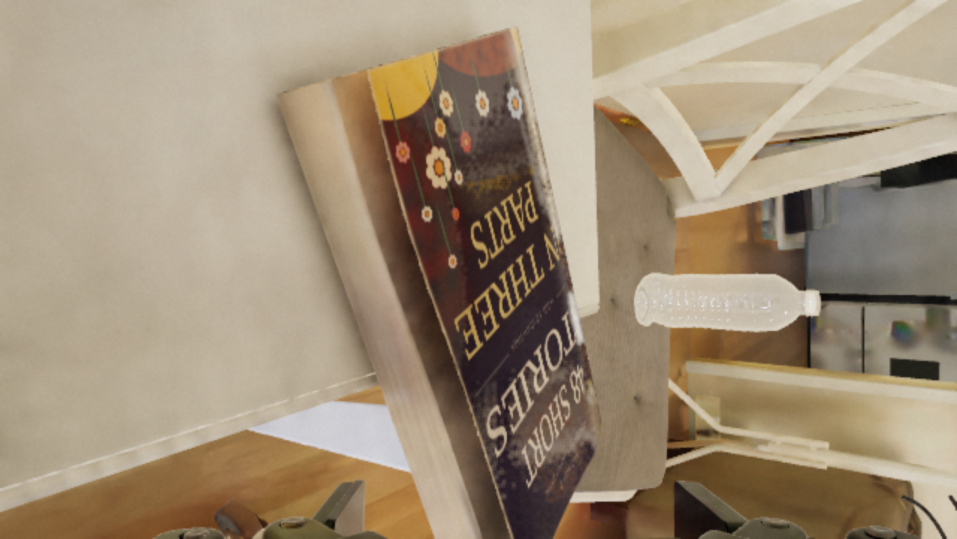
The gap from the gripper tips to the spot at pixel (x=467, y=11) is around 0.195 metres.
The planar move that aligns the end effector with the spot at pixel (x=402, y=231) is 0.036 metres to the left and 0.082 metres up.
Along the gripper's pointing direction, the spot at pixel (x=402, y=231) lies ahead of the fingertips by 0.007 metres.
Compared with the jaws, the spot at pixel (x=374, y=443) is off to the left.
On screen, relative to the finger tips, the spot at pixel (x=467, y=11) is higher.
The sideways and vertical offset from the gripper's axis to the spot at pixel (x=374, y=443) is 0.109 metres to the left and 0.070 metres down.
